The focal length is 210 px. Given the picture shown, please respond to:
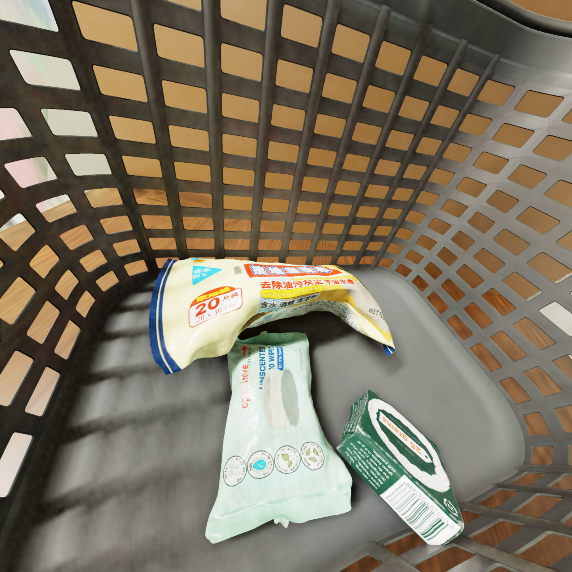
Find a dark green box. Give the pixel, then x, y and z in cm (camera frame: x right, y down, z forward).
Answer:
[412, 489], at (6.7, 10.8, 11.3)

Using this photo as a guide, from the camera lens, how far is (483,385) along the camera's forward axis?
8.49 inches

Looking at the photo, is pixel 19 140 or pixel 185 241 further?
pixel 185 241

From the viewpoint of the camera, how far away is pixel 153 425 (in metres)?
0.150

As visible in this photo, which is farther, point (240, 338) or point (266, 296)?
point (240, 338)

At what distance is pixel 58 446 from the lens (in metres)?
0.131

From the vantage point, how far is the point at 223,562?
116 mm

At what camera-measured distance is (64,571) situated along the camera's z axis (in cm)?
10.5

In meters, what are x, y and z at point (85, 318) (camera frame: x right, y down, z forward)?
(-0.162, 0.026, 0.171)

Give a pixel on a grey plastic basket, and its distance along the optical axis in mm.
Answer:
[96,498], 122 mm

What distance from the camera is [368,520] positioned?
13.6cm

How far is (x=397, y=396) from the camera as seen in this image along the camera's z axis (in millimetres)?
199

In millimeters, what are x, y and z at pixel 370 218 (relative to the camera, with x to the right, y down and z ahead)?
(99, -79, 247)

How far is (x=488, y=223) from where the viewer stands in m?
0.324

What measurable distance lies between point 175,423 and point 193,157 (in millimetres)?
199

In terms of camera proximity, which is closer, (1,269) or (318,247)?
(1,269)

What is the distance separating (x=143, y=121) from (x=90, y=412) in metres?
0.410

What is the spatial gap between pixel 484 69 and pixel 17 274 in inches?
14.23

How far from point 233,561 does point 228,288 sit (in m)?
0.155
